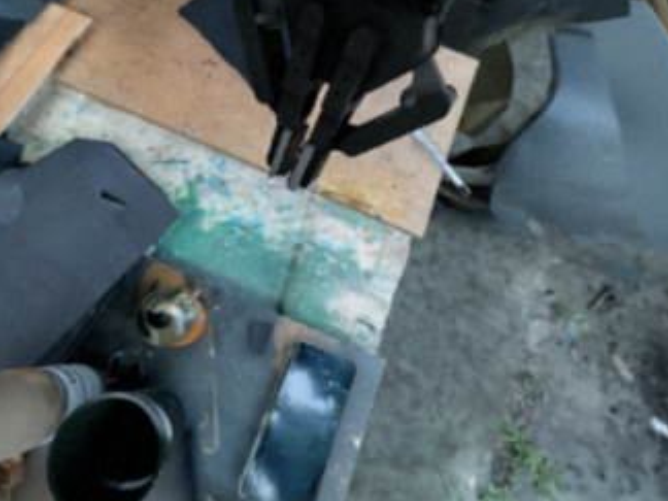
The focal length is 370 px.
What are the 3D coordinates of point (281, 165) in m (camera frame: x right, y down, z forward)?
(-0.035, -0.054, 0.226)

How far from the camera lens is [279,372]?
43.7cm

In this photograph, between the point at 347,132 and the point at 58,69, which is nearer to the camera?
the point at 347,132

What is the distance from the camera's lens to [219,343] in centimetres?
43.0

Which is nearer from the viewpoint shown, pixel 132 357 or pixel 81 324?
pixel 132 357

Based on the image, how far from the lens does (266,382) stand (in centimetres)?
43.2

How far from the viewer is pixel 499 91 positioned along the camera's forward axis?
4.805ft

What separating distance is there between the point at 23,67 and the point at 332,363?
561 millimetres

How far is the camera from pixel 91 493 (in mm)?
301

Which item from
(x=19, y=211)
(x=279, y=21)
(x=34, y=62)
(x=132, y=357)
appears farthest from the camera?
(x=34, y=62)

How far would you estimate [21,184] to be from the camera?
39.5 centimetres

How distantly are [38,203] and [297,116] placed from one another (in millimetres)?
377

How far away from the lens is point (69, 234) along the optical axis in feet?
1.315

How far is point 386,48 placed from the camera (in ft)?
0.546

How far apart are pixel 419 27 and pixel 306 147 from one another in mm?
84

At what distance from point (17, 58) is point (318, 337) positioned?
549 mm

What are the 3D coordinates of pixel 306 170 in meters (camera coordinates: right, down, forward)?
(-0.019, -0.050, 0.225)
